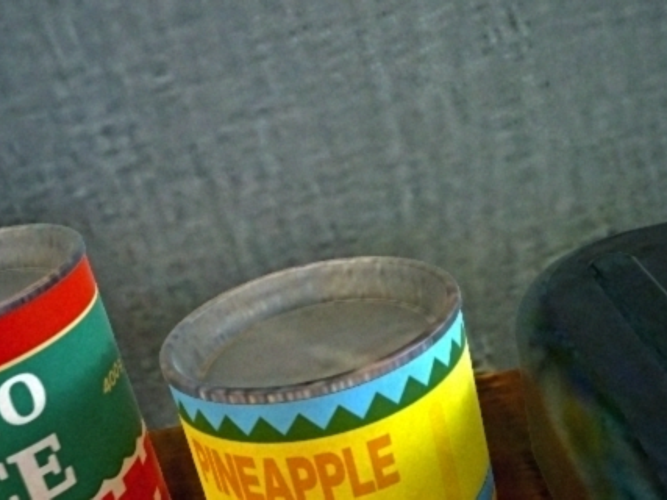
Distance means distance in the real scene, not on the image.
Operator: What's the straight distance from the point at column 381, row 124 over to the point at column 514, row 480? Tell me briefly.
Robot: It comes to 9.9 centimetres.
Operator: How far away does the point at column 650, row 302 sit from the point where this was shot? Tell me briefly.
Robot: It's 19.3 centimetres away.
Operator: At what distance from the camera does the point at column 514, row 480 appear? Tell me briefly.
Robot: Depth: 21.7 centimetres.
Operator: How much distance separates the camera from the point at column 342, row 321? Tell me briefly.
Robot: Depth: 21.1 centimetres.
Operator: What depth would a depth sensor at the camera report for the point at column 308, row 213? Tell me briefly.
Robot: 25.0 centimetres from the camera.
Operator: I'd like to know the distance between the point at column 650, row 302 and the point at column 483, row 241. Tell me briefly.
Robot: The distance is about 6.5 centimetres.
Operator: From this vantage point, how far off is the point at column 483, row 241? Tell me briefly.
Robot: 25.1 centimetres or so.
